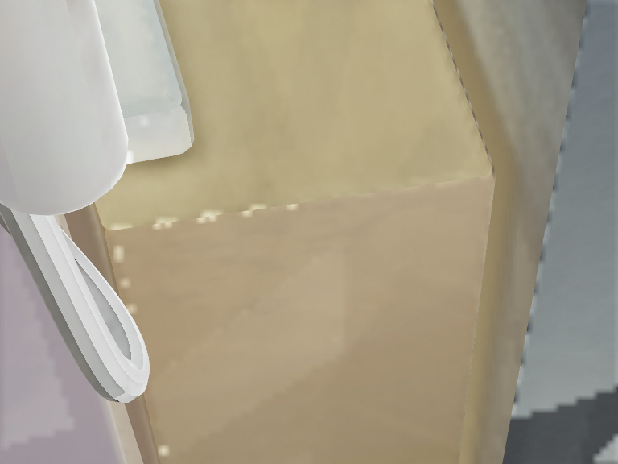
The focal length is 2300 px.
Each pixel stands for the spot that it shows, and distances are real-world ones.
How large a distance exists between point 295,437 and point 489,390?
61mm

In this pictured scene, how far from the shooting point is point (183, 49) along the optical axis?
1.860 ft

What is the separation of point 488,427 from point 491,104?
0.561ft

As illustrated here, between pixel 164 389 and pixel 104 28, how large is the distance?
0.469 feet

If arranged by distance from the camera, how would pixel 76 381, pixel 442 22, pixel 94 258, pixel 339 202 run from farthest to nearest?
pixel 94 258, pixel 76 381, pixel 442 22, pixel 339 202

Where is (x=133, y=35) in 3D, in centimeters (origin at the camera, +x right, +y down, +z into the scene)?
(-4.1, -4.6, 53.7)

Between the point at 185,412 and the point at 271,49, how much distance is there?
143 mm

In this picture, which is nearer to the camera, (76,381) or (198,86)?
(198,86)

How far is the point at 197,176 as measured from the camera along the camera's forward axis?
21.76 inches

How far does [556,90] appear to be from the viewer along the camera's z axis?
49.3 cm

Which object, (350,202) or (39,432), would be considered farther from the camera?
(39,432)

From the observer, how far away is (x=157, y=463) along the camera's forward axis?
0.714 meters

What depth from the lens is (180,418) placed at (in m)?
0.671

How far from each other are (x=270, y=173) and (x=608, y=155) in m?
0.085

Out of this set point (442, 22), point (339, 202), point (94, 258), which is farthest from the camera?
point (94, 258)

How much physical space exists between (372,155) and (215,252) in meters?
0.047

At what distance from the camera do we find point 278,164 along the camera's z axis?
0.553 metres

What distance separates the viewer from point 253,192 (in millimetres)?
550

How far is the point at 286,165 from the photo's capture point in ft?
1.815

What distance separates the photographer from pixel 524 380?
2.098 feet

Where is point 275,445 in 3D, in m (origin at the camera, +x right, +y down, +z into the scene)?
(-0.010, 0.066, 0.706)

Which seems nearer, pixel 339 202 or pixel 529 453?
pixel 339 202

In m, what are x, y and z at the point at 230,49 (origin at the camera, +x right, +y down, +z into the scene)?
(-0.019, -0.045, 0.567)
